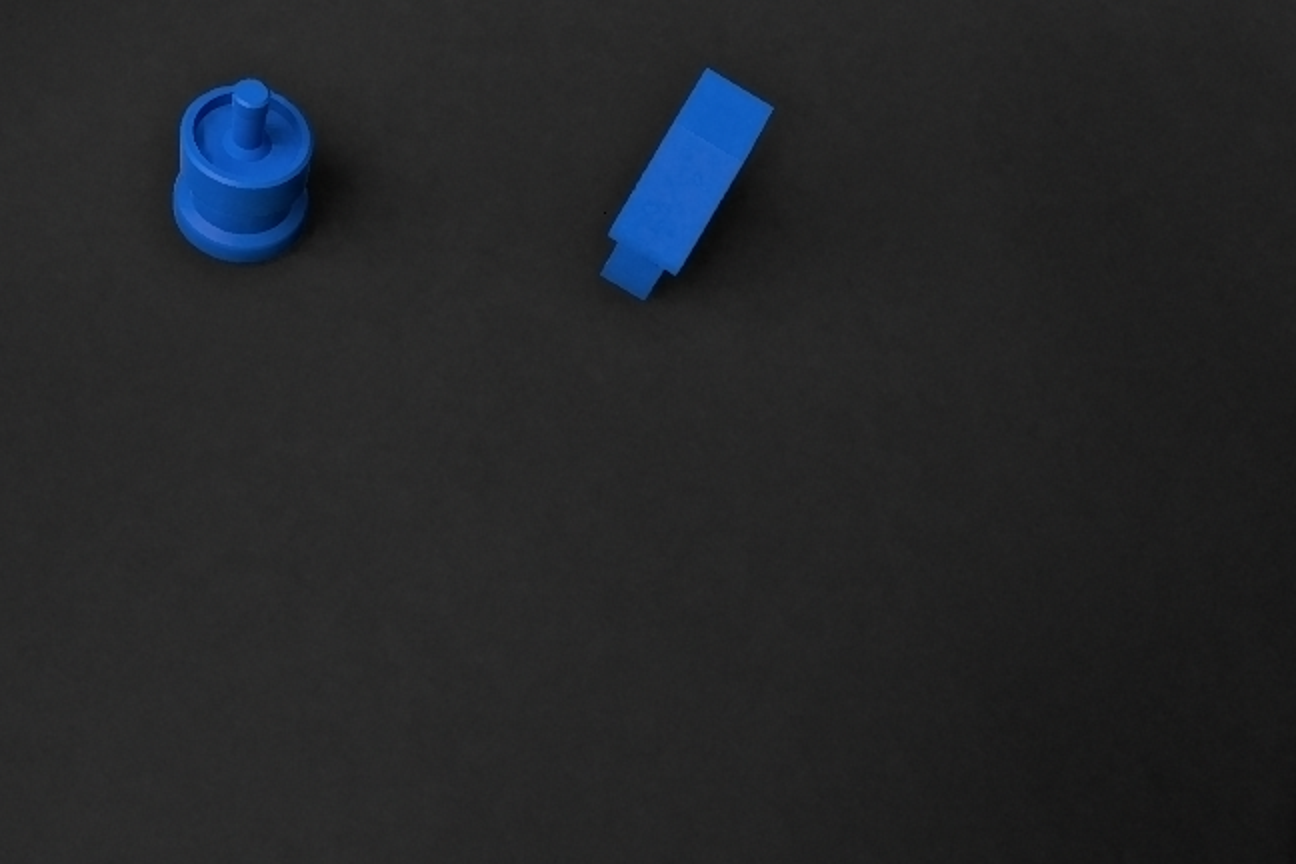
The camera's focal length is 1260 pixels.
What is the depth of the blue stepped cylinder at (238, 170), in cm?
12.9
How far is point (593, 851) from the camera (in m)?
0.12
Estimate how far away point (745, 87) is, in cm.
18.1
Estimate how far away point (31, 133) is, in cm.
14.0
